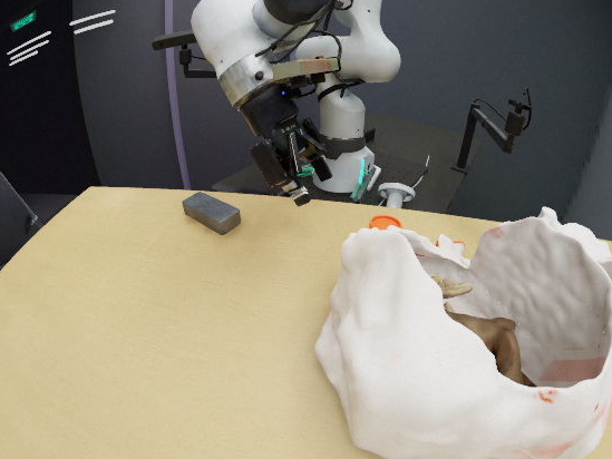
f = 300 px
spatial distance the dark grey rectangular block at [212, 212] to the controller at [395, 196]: 40.6 centimetres
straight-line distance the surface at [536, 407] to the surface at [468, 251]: 36.9 centimetres
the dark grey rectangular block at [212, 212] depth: 52.9 centimetres
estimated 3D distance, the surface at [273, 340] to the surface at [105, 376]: 22.7 centimetres
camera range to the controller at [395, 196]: 67.6 centimetres
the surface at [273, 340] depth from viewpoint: 34.4 centimetres
